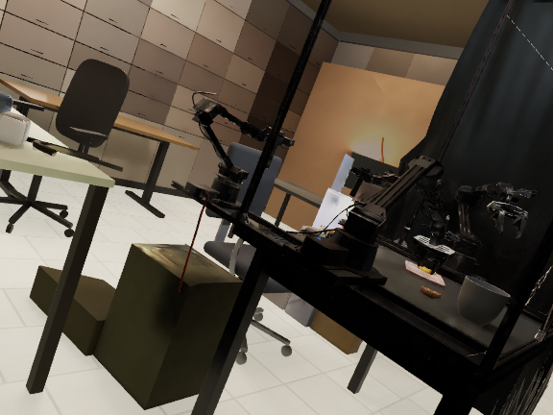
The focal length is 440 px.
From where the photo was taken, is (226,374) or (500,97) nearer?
(226,374)

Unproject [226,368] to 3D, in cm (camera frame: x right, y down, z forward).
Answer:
(-15.9, 49.9, 136.5)

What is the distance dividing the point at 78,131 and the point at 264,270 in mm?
1685

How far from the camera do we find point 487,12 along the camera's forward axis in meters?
2.22

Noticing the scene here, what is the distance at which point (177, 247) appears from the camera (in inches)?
69.28

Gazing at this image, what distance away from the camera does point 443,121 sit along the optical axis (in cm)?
231.1

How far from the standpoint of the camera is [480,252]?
218.3 cm

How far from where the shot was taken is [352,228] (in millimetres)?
1249

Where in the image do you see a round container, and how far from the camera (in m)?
[474,307], 1.315 m

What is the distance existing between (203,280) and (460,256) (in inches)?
43.53

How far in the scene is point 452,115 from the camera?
2.27m

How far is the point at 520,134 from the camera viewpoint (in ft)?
6.95

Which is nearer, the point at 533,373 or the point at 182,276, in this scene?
the point at 182,276

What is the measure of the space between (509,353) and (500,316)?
0.55 m

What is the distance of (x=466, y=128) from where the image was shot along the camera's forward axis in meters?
2.23

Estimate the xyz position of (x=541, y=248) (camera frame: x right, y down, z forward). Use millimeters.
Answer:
(494, 77, 872)

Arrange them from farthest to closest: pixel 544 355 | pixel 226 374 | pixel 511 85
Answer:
pixel 511 85
pixel 544 355
pixel 226 374

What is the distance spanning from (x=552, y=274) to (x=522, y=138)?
24.47 inches
